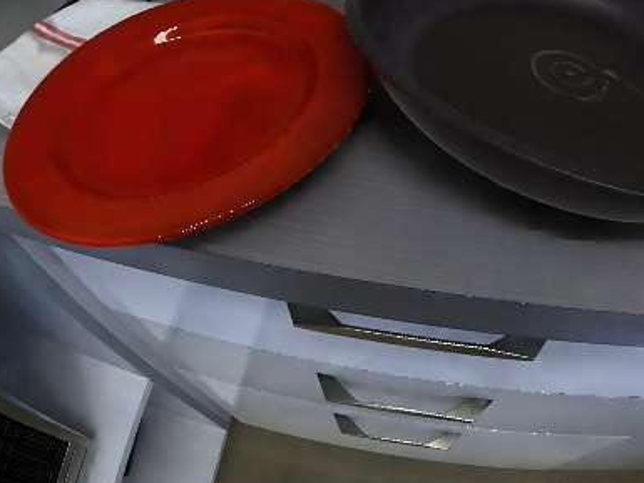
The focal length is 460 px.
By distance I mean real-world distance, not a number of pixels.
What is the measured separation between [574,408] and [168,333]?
0.448 meters

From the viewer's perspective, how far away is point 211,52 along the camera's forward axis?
32.3cm

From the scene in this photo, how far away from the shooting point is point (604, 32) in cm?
30.2

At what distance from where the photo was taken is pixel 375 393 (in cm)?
47.9

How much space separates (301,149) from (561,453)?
70.4 cm

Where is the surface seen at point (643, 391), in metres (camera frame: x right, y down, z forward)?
(0.297, 0.150, 0.338)

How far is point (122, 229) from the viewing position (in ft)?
0.669

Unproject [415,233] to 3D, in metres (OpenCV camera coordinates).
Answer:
(0.045, -0.004, 0.215)

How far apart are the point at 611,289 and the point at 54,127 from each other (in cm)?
35.1

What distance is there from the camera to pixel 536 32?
0.301 m

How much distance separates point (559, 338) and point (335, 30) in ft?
0.790

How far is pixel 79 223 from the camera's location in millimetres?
211

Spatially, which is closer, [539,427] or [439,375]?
[439,375]

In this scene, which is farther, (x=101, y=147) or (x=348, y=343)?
(x=348, y=343)

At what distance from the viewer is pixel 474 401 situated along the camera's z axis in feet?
1.370

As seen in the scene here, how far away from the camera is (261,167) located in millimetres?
223

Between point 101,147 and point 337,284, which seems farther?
point 101,147

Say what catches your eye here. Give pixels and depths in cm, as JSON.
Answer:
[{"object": "red plate", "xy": [138, 101], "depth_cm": 29.7}, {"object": "drawer", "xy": [390, 401], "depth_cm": 49.8}]
